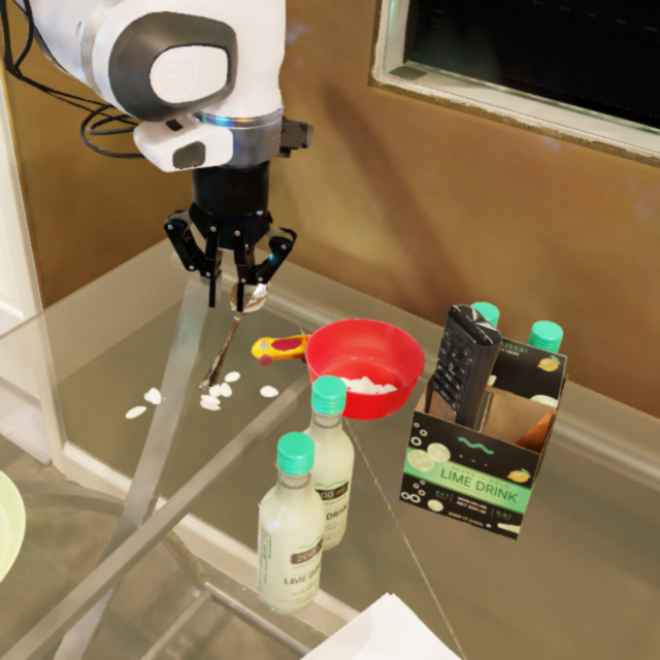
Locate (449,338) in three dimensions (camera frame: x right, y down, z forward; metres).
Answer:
(0.095, 0.007, 0.652)

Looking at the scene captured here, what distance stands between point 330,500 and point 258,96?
350 mm

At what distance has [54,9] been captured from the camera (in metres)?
0.68

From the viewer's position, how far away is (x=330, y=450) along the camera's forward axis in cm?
62.2

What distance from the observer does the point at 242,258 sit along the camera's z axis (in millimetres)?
825

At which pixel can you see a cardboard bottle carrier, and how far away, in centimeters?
(476, 481), 68.5 centimeters

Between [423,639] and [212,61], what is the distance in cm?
47.9

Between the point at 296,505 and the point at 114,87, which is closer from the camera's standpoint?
the point at 296,505

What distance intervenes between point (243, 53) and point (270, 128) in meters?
0.08

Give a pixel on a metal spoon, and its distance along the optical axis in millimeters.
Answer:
(253, 303), 956 millimeters

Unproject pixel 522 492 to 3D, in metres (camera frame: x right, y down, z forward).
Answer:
(0.157, 0.133, 0.671)

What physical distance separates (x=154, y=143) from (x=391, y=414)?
0.34 metres

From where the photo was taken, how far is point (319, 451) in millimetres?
622

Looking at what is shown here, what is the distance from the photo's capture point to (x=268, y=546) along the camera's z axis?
59.0cm

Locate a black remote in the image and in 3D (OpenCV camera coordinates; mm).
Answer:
[457, 392], at (102, 50, 656)

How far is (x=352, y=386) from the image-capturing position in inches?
33.25

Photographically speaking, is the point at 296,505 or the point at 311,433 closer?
the point at 296,505

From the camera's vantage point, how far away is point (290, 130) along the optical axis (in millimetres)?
819

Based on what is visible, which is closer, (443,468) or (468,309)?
(468,309)

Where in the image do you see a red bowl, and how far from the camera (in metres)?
(332,343), 0.869 metres

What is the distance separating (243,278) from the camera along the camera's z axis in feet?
2.77
